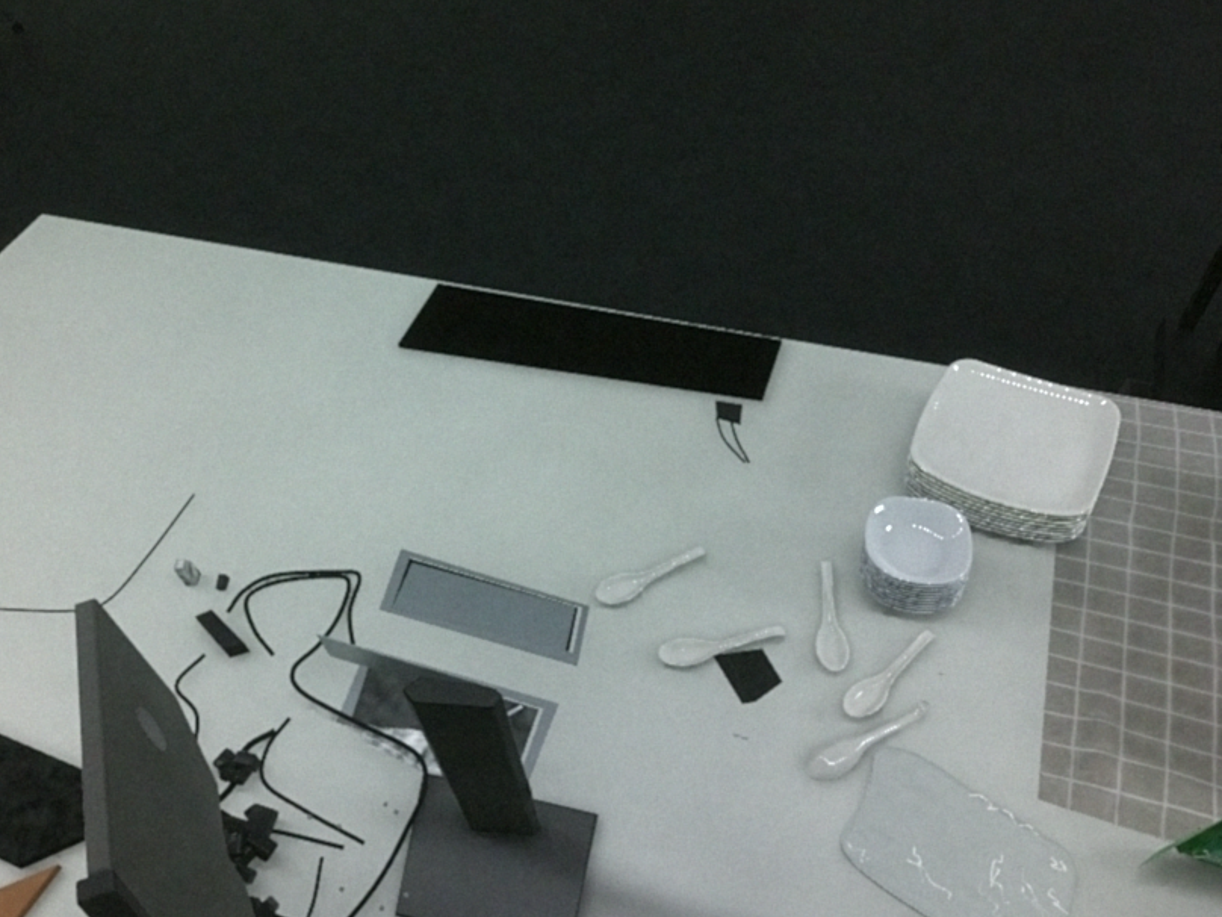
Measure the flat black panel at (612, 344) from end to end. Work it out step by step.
Real size ≈ 61.8 cm
Edges: (416, 315), (774, 369)
Size in the image = √((774 − 416)² + (369 − 315)²) = 362 px
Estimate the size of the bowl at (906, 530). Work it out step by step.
Real size ≈ 12.7 cm
Edges: (865, 540), (970, 540)
Size in the image = 970 − 865 = 105 px
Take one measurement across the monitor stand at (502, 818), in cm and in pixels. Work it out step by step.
Real size ≈ 20.7 cm
Edges: (423, 802), (594, 838)
Size in the image = √((594 − 423)² + (838 − 802)²) = 175 px
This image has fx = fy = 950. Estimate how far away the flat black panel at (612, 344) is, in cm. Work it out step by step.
Depth = focal length × real size ÷ size in the image = 950 × 61.8 ÷ 362 = 162.2 cm
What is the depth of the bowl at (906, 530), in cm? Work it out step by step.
Depth = focal length × real size ÷ size in the image = 950 × 12.7 ÷ 105 = 114.9 cm
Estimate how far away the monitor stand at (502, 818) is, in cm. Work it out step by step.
Depth = focal length × real size ÷ size in the image = 950 × 20.7 ÷ 175 = 112.4 cm
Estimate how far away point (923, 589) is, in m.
1.159
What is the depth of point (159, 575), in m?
1.406
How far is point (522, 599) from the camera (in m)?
1.305
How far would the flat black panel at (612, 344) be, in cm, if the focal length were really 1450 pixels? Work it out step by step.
Depth = focal length × real size ÷ size in the image = 1450 × 61.8 ÷ 362 = 247.5 cm
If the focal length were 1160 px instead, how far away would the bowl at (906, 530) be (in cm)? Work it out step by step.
Depth = focal length × real size ÷ size in the image = 1160 × 12.7 ÷ 105 = 140.3 cm
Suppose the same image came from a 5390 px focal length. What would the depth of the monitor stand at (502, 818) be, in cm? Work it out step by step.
Depth = focal length × real size ÷ size in the image = 5390 × 20.7 ÷ 175 = 637.6 cm
